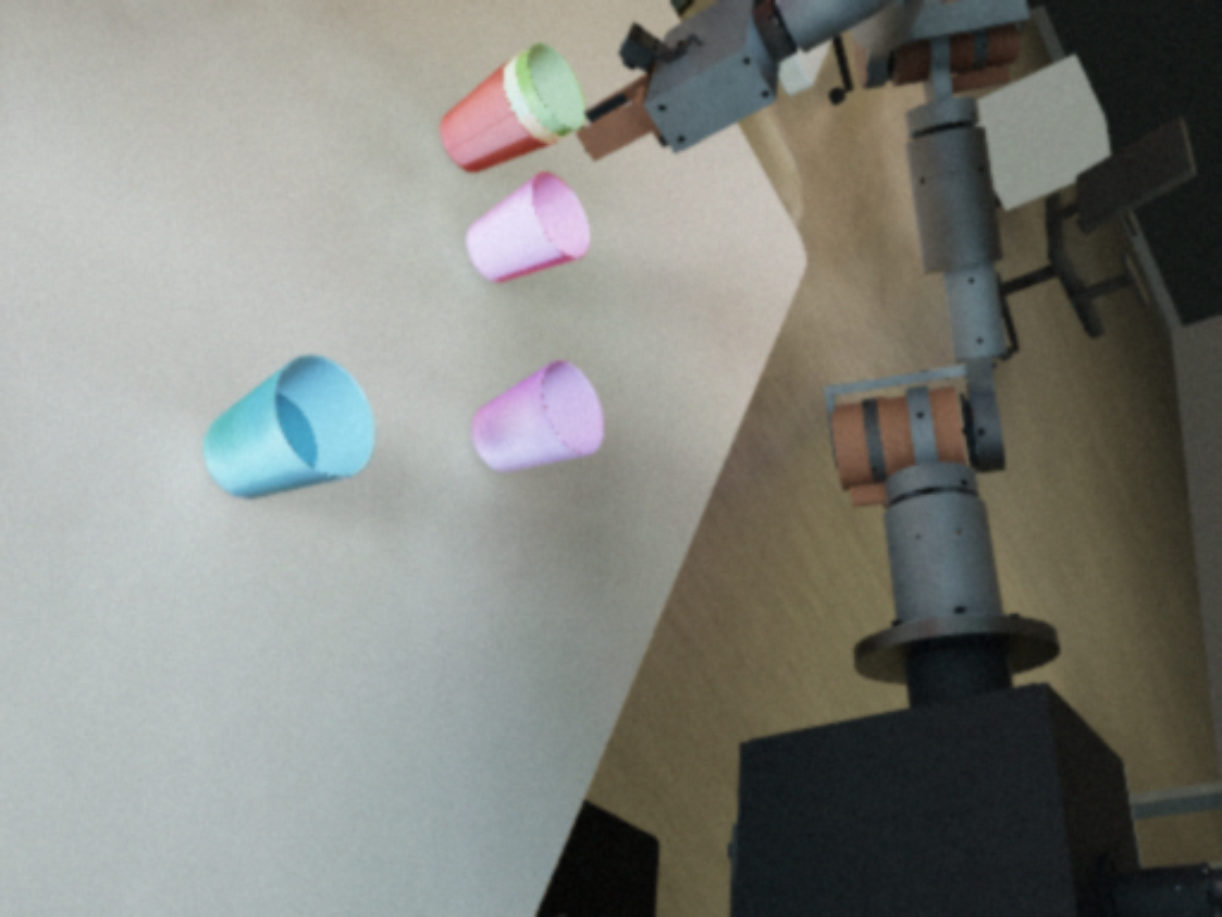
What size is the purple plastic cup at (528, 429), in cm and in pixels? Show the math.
Physical size: about 10.2 cm
Endpoints: (480, 454), (596, 395)
Size in the image = sqrt((596 - 480)^2 + (454 - 395)^2) = 130 px
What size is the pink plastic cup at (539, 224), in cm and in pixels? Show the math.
Physical size: about 10.3 cm
Endpoints: (470, 260), (579, 205)
Size in the image = sqrt((579 - 470)^2 + (260 - 205)^2) = 122 px
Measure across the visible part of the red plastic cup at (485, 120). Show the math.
Physical size: about 6.1 cm
Endpoints: (470, 93), (508, 160)
Size in the image = sqrt((508 - 470)^2 + (160 - 93)^2) = 77 px
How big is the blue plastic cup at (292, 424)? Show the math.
Physical size: about 9.9 cm
Endpoints: (203, 444), (369, 407)
Size in the image = sqrt((369 - 203)^2 + (444 - 407)^2) = 170 px
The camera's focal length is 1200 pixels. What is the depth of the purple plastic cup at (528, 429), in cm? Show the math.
Distance from the camera = focal length * physical size / size in the image = 1200 * 10.2 / 130 = 94.2 cm
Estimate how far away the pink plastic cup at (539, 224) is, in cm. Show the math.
Distance from the camera = focal length * physical size / size in the image = 1200 * 10.3 / 122 = 101.3 cm
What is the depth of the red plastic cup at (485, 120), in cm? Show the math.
Distance from the camera = focal length * physical size / size in the image = 1200 * 6.1 / 77 = 95.1 cm
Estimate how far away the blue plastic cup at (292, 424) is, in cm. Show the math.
Distance from the camera = focal length * physical size / size in the image = 1200 * 9.9 / 170 = 69.9 cm
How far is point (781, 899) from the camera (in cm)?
96.4
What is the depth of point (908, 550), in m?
1.074
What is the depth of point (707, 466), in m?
1.234
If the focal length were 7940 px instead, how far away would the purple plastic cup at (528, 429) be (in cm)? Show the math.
Distance from the camera = focal length * physical size / size in the image = 7940 * 10.2 / 130 = 623.0 cm
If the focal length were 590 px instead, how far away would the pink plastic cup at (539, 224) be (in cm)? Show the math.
Distance from the camera = focal length * physical size / size in the image = 590 * 10.3 / 122 = 49.8 cm
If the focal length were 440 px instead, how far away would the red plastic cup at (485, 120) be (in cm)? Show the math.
Distance from the camera = focal length * physical size / size in the image = 440 * 6.1 / 77 = 34.9 cm
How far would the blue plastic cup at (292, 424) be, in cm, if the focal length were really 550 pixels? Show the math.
Distance from the camera = focal length * physical size / size in the image = 550 * 9.9 / 170 = 32.0 cm
